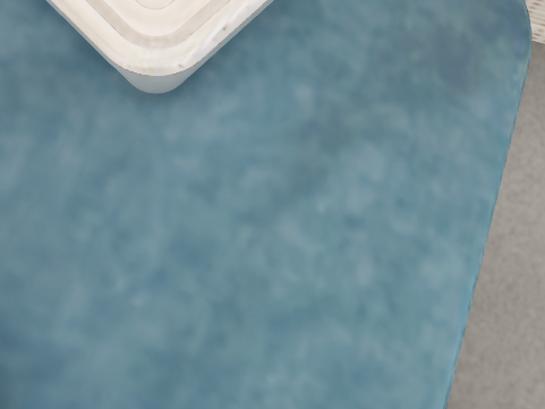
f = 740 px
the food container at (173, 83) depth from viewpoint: 0.354 metres
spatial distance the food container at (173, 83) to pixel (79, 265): 0.096 metres
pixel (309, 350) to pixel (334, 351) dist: 0.012 metres
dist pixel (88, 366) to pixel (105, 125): 0.115 metres
